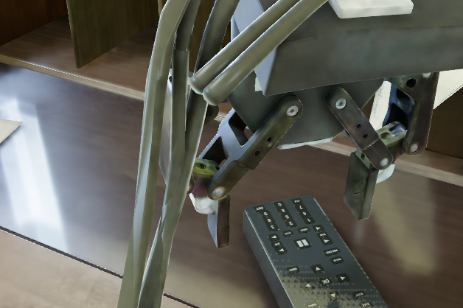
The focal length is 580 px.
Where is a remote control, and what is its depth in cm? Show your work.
Location: (307, 233)
Opposite edges: (270, 288), (342, 240)
Size in the image = √((342 − 270)² + (288 − 240)²) = 87 px
Physical size ≈ 6.1 cm
Depth = focal length × physical size ÷ size in the image = 580 × 6.1 ÷ 87 = 40.7 cm
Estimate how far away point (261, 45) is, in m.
0.132
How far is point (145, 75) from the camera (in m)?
0.654
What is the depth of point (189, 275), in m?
0.405
